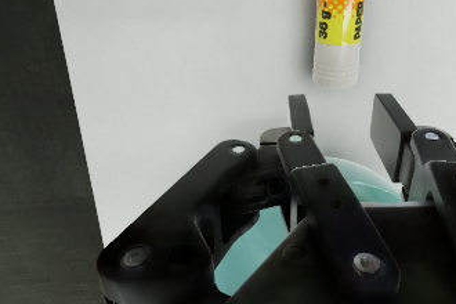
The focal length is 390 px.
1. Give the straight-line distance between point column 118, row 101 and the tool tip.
About 174mm.
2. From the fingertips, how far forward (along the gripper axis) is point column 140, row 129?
About 104mm.
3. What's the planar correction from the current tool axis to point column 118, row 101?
Left: 136mm / down: 38mm.
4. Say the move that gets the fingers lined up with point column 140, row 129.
Left: 125mm / down: 61mm.
